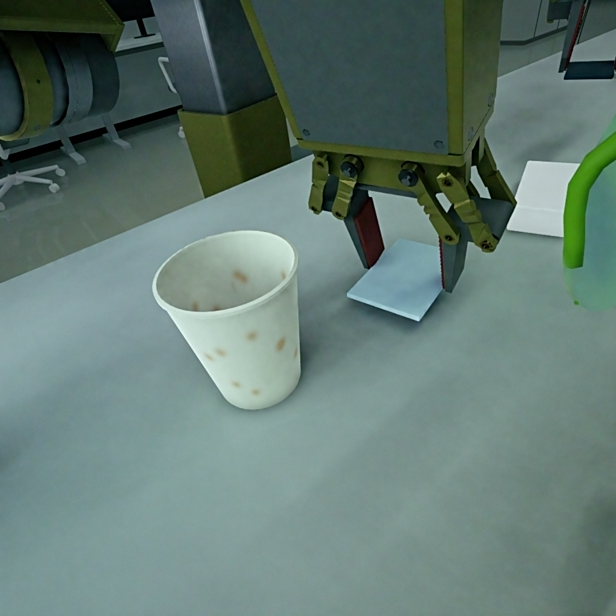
which farther the light blue flat rectangle near <393, 281> vs the dark flat rectangle near <577, 73>: The dark flat rectangle
point <89, 249> camera depth: 42.5 centimetres
Euclidean the spotted cup near <242, 346>–point <89, 249>: 32.4 centimetres
distance camera to the spotted cup near <242, 346>: 19.1 centimetres
